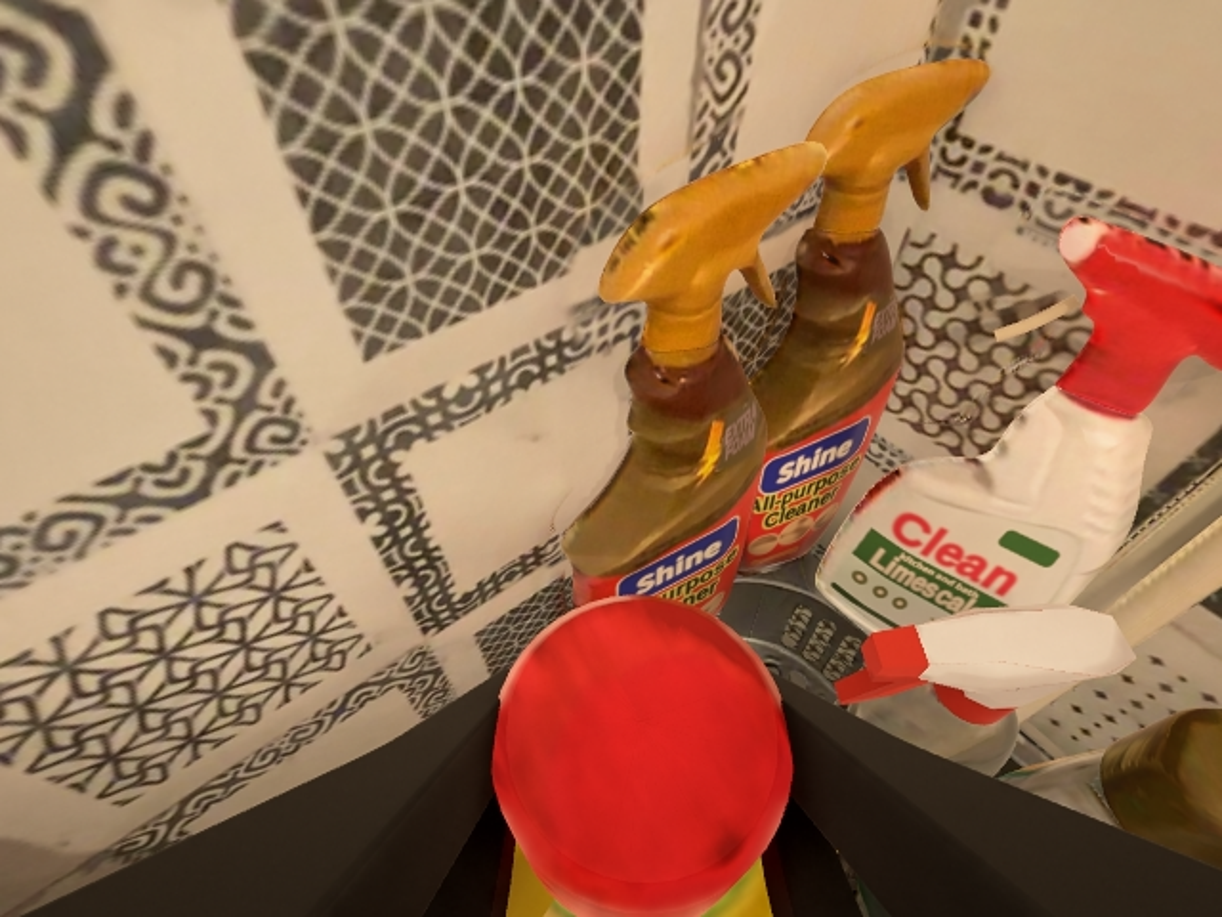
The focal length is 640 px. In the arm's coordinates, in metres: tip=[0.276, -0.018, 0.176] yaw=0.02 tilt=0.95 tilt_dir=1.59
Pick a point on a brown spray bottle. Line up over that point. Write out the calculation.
Brown spray bottle: pixel (718, 423)
Going straight down, the gripper lands at: (617, 896)
Offset right in the picture ≈ 0.036 m
Offset up in the picture ≈ 0.129 m
Picture right, in the arm's axes = (cos(yaw), sin(yaw)) = (cos(0.02), sin(0.02)) = (1.000, 0.020)
Picture up, in the arm's axes = (-sin(yaw), cos(yaw)) = (-0.020, 1.000)
Move = offset right · picture right + offset up · picture up = 0.036 · (1.000, 0.020) + 0.129 · (-0.020, 1.000) = (0.033, 0.130) m
Target = tip + move = (0.276, -0.018) + (0.033, 0.130) = (0.309, 0.112) m
Length of the move = √(0.033² + 0.130²) = 0.134 m
Lined up before the move (within 0.02 m)? 0.134 ≥ 0.02, so no
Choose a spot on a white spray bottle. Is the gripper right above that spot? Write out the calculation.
White spray bottle: pixel (1035, 522)
Going straight down, the gripper lands at: (617, 896)
Offset right in the picture ≈ 0.174 m
Offset up in the picture ≈ 0.121 m
Picture right, in the arm's axes = (cos(yaw), sin(yaw)) = (cos(0.02), sin(0.02)) = (1.000, 0.020)
Picture up, in the arm's axes = (-sin(yaw), cos(yaw)) = (-0.020, 1.000)
Move = offset right · picture right + offset up · picture up = 0.174 · (1.000, 0.020) + 0.121 · (-0.020, 1.000) = (0.172, 0.124) m
Target = tip + move = (0.276, -0.018) + (0.172, 0.124) = (0.448, 0.106) m
Length of the move = √(0.172² + 0.124²) = 0.212 m
Lined up (within 0.02 m)? 0.212 ≥ 0.02, so no
